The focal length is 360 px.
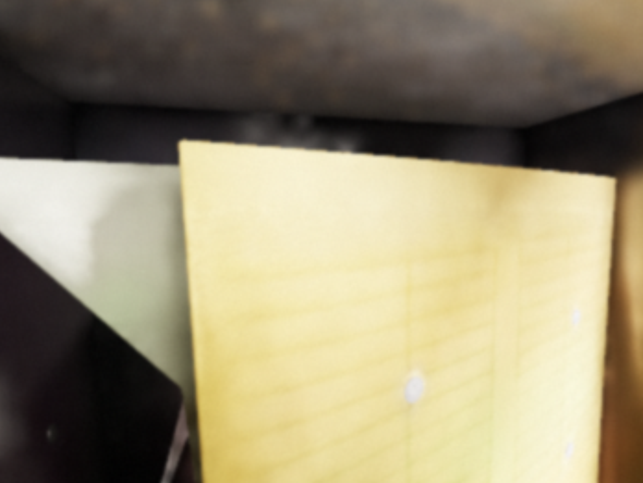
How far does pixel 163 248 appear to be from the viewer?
0.120 metres

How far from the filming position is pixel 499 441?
141 millimetres

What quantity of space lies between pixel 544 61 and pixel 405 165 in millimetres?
96

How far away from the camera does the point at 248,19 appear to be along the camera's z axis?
0.385ft

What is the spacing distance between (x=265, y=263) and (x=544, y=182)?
0.422 ft

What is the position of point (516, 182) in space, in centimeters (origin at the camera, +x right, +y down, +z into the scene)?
(7.9, -2.3, 13.4)

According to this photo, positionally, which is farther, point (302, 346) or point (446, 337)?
point (446, 337)

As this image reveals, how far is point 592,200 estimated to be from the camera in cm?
17.5

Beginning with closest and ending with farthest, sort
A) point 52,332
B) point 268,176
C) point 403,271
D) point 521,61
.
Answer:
point 268,176
point 403,271
point 521,61
point 52,332

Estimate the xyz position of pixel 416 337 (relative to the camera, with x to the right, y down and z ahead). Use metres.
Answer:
(0.032, 0.031, 0.112)

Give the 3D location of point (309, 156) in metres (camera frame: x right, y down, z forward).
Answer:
(-0.002, -0.021, 0.090)

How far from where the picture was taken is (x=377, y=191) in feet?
0.329

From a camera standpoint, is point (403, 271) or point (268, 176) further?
point (403, 271)

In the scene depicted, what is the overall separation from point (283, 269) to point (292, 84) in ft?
0.390

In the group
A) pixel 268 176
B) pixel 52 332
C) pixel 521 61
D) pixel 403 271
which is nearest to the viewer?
pixel 268 176

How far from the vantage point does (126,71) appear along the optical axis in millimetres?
162

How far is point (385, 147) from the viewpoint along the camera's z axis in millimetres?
242

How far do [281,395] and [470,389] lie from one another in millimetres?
78

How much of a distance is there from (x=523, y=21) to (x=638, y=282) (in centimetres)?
16.5

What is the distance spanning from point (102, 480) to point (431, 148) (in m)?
0.287

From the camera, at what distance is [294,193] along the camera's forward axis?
88 millimetres

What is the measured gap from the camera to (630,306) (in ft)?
0.618

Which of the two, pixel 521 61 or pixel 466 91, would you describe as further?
pixel 466 91
